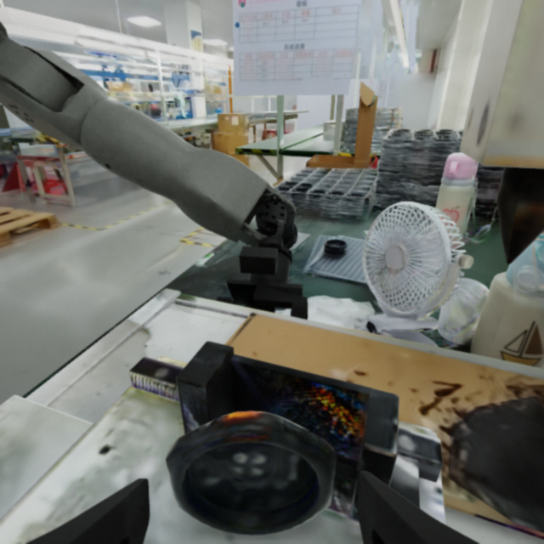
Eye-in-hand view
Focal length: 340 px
- Must the end effector translate rightward to align with point <510, 427>?
- Yes
- What's the planar correction from the current tool axis to the white desk fan at <399, 264> in mm?
- 176 mm to the right and 36 mm up
- the round black housing at <275, 467> less than 30 mm from the end effector fingertips
- Yes
- Distance of the white desk fan at <399, 264> from the lens in mm?
- 461 mm
